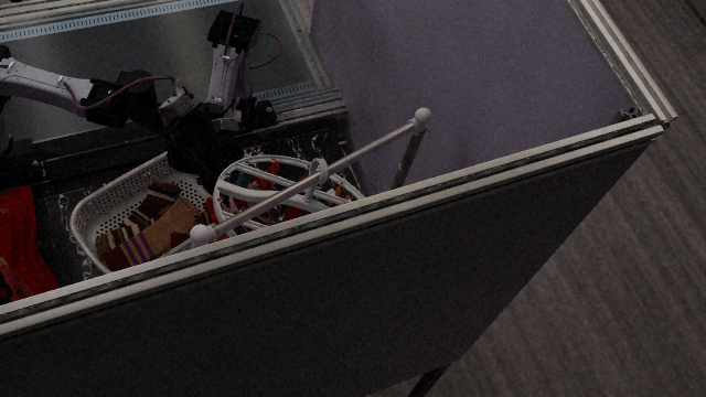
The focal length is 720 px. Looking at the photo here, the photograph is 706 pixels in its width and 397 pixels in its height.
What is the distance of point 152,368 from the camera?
0.943 metres

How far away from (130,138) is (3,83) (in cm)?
51.8

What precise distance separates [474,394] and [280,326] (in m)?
1.634

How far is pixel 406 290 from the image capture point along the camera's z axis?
1099 mm

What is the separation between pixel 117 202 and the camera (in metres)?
1.768

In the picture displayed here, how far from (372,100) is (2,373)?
4.083 ft

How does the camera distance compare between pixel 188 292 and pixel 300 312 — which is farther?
pixel 300 312

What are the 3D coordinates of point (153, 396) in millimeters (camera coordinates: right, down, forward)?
(-291, 289, 1045)

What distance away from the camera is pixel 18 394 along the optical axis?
0.834m

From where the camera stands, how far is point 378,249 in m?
0.902

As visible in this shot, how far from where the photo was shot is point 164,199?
177.8 cm

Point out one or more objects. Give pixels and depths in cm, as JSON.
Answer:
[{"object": "brown striped sock", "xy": [161, 192], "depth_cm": 178.7}, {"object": "white oval hanger", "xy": [214, 208], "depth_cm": 127.0}]

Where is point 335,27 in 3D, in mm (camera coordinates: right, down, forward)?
(-47, -471, 1964)

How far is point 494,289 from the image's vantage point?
51.69 inches

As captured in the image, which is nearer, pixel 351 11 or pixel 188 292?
pixel 188 292

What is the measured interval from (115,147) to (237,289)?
3.841 ft

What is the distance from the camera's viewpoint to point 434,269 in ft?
3.491

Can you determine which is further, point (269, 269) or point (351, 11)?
point (351, 11)
